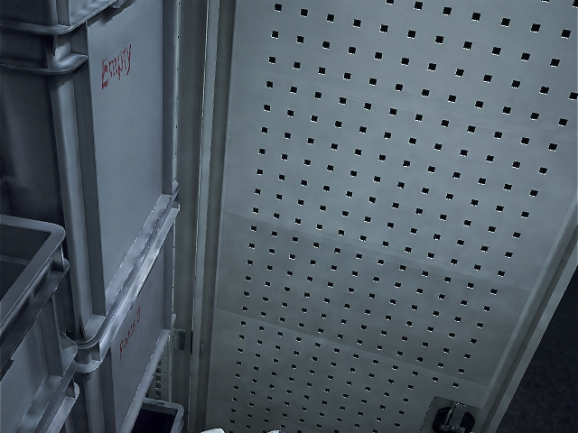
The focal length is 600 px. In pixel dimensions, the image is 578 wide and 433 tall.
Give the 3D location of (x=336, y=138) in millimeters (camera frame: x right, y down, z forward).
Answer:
(73, -120, 922)

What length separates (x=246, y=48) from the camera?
0.89 metres

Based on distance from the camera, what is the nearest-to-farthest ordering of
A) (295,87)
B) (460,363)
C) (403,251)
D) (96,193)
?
(96,193), (295,87), (403,251), (460,363)

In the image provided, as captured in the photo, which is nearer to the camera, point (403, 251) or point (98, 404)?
point (98, 404)

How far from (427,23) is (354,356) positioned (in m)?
0.65

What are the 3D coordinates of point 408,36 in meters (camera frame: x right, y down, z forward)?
(0.166, -0.250, 0.831)

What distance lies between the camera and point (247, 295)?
3.798ft

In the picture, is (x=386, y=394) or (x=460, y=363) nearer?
(x=460, y=363)

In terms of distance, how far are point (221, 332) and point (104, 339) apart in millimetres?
451

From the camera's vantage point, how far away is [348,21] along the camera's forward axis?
2.714 feet

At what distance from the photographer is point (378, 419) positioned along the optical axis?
4.052 feet

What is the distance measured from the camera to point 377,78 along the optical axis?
33.74 inches

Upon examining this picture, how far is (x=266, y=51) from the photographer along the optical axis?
0.88 meters

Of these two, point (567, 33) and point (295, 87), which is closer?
point (567, 33)

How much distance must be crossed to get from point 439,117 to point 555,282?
1.106 ft

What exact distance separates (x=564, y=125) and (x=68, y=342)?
2.293 feet

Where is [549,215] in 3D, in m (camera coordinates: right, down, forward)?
(0.389, -0.002, 0.895)

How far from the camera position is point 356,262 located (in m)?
1.03

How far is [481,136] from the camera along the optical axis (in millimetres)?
861

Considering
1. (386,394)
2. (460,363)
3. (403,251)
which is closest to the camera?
(403,251)

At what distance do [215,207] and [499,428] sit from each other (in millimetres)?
1897

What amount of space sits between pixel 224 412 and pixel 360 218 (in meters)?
0.62

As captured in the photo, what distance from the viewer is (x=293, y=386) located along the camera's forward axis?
123.2 cm
